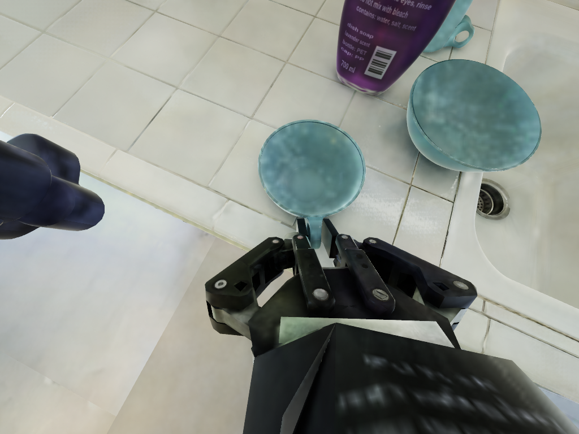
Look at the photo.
(1) Camera distance of point (95, 260)?
Solution: 1029 mm
(2) Could you work out the distance between point (306, 66) and the blue cup at (307, 170)?
Solution: 175 mm
(3) If I'm looking through this camera, how far away is the blue bowl at (461, 120)?
Solution: 228 mm
(4) Nearer to camera: point (554, 228), or point (232, 148)?
Solution: point (232, 148)
(5) I'd like the distance from the camera to point (422, 97).
Solution: 219 mm
(6) depth of point (210, 291)
Solution: 77 mm
(7) Q: distance between the blue bowl at (461, 120) and point (232, 148)?
Solution: 311 mm
